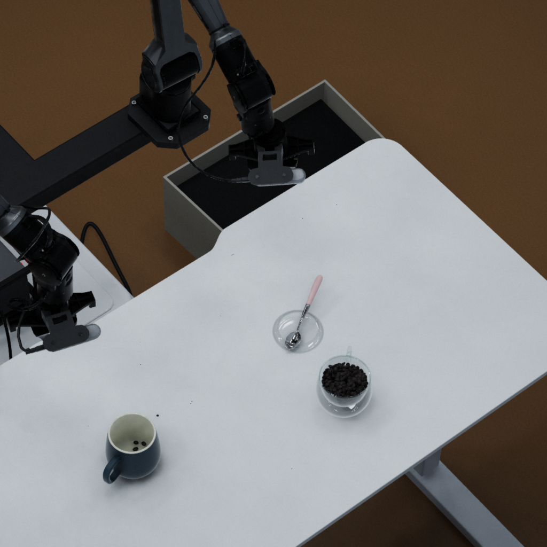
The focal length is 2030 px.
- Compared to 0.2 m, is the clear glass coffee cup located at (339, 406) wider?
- nope
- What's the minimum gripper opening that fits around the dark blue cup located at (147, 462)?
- about 0.09 m
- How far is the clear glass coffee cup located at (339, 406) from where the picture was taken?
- about 3.47 m
